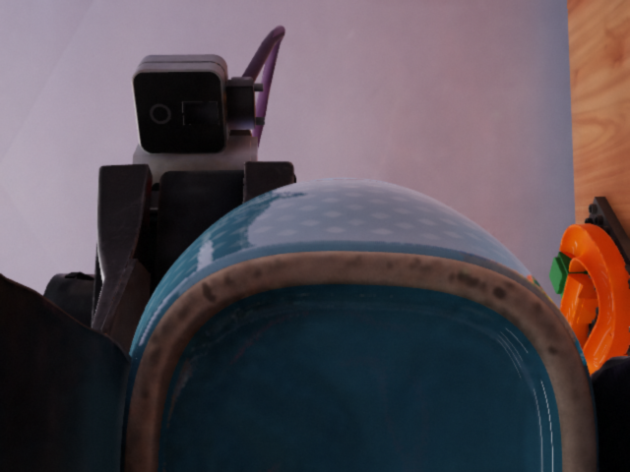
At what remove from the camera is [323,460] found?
0.255 ft

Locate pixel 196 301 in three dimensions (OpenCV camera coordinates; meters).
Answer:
(-0.012, 0.007, 0.075)

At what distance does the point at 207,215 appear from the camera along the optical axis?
0.315 metres

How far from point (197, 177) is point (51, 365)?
0.848 ft

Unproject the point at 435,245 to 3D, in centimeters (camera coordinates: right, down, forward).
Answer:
(1.3, 0.1, 7.9)

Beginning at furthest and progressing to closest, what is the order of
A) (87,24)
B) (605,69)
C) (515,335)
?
1. (87,24)
2. (605,69)
3. (515,335)

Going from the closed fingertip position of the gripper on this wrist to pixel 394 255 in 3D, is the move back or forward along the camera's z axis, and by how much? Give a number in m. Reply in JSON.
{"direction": "back", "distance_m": 0.018}

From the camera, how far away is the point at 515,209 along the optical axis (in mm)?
764

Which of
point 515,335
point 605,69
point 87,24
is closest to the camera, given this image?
point 515,335

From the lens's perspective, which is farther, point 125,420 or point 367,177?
point 367,177

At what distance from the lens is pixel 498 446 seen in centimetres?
7.7

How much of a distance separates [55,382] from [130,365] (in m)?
0.024

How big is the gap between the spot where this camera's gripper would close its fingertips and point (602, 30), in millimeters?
619

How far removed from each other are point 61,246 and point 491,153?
468mm

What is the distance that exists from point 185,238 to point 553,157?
0.557 meters

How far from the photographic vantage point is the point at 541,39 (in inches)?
30.10

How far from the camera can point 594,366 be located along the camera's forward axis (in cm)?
62.5

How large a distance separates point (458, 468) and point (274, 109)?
705mm

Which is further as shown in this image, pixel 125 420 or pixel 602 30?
pixel 602 30

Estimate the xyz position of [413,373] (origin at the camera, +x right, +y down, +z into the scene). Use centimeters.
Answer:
(1.1, 1.5, 7.8)

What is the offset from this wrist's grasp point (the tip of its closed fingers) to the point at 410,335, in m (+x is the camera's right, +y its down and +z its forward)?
(0.005, -0.004, -0.016)

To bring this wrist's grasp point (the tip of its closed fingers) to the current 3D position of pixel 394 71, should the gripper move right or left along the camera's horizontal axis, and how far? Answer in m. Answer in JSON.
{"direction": "right", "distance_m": 0.079}

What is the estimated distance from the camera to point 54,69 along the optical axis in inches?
29.85

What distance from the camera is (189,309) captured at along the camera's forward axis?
0.247 feet

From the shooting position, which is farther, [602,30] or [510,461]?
[602,30]

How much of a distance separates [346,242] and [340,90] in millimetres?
702

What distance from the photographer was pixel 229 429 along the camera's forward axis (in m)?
0.078
